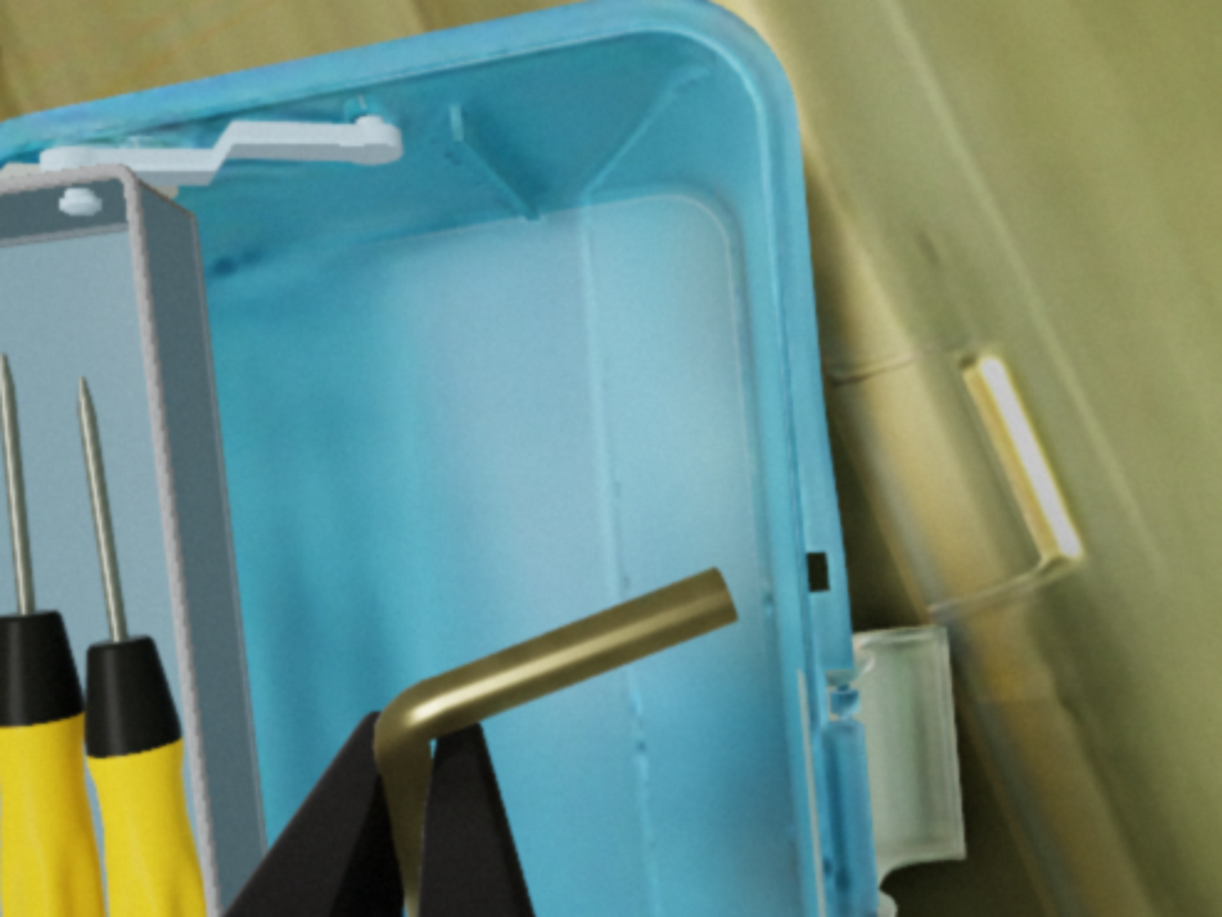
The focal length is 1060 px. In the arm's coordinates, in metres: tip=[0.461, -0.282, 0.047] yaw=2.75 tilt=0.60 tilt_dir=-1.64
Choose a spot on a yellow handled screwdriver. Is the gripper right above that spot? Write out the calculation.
Yellow handled screwdriver: at (43, 888)
Going straight down, the gripper lands at: (616, 578)
Offset right in the image ≈ -0.086 m
Offset up in the image ≈ -0.045 m
Image right, in the arm's axes = (cos(yaw), sin(yaw)) = (cos(2.75), sin(2.75)) = (-0.924, 0.382)
Image up, in the arm's axes = (-sin(yaw), cos(yaw)) = (-0.382, -0.924)
Move = offset right × image right + offset up × image up = -0.086 × (-0.924, 0.382) + (-0.045) × (-0.382, -0.924) = (0.097, 0.009) m
Goal = tip + move = (0.461, -0.282) + (0.097, 0.009) = (0.558, -0.273) m
Distance to move = √(0.097² + 0.009²) = 0.097 m
Lined up (within 0.02 m)? 0.097 ≥ 0.02, so no
